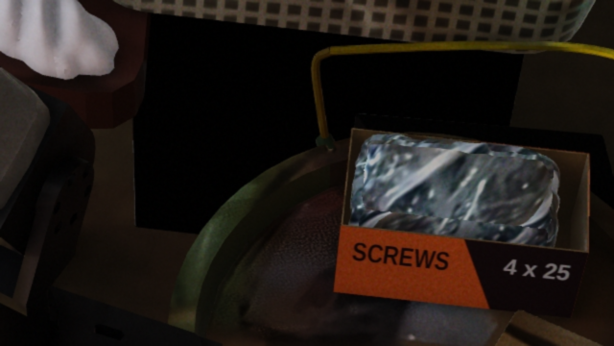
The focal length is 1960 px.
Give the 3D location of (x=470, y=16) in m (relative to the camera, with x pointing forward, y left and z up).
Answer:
(1.057, -0.088, 0.084)

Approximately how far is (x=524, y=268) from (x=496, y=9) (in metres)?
0.142

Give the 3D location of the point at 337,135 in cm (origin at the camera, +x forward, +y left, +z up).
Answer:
(122.9, -1.9, 2.3)

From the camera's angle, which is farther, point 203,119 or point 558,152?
point 203,119

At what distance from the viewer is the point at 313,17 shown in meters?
1.069

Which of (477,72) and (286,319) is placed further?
(477,72)

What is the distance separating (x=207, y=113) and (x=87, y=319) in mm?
317

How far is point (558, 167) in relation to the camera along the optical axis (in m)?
1.053

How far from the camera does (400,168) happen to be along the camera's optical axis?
1.017 metres

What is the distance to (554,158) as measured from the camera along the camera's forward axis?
1.047m

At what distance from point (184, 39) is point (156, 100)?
2.38 inches

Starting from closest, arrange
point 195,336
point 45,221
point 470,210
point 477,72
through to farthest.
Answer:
point 45,221 → point 195,336 → point 470,210 → point 477,72

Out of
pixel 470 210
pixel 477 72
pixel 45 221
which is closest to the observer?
pixel 45 221

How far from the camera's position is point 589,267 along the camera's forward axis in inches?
42.15

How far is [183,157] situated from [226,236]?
21.6cm

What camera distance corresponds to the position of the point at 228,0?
3.497 feet

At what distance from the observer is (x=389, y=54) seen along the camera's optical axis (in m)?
1.167

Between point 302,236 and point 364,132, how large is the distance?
73 mm

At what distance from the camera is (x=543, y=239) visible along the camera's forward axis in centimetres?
100.7

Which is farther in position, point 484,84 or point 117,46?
point 484,84

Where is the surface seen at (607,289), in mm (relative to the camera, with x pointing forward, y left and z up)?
(1061, -163, -63)

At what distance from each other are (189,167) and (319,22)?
22.9cm

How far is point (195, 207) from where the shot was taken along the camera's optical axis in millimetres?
1300
